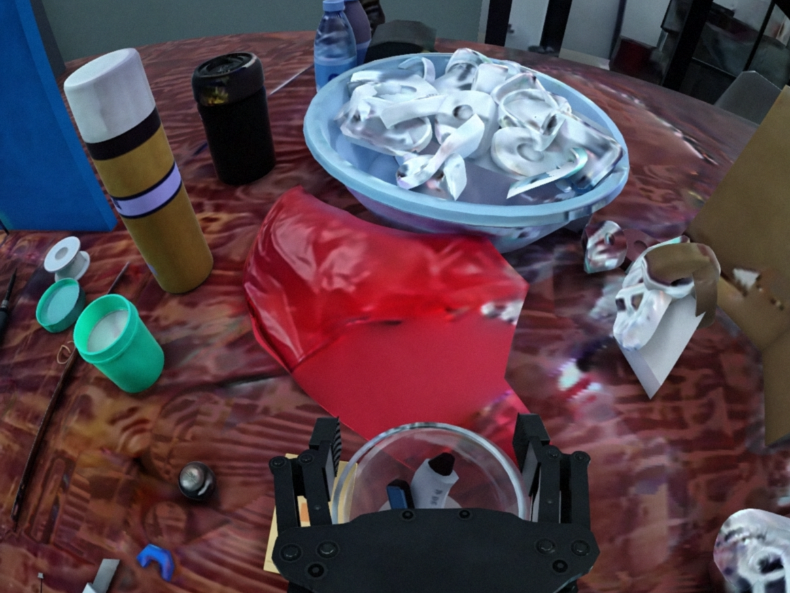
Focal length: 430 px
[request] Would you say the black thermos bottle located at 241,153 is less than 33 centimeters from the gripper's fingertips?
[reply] No.
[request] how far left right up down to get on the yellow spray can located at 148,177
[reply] Correction is 21.4 centimeters left and 9.4 centimeters up.
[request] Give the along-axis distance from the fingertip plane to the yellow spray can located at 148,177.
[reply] The yellow spray can located at 148,177 is 17.0 centimeters ahead.
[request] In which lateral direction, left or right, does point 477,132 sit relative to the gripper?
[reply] From what I can see, right.
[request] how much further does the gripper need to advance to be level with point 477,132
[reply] 25.4 centimeters along the approach axis.
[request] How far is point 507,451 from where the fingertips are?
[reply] Roughly 16.2 centimeters.
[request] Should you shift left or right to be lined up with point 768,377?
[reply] Right, judging by the image.
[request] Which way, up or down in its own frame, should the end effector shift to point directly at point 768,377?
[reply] In gripper coordinates, pointing straight at point 768,377 requires the gripper to move down.
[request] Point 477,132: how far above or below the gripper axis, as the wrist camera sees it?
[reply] 11.1 centimeters up.
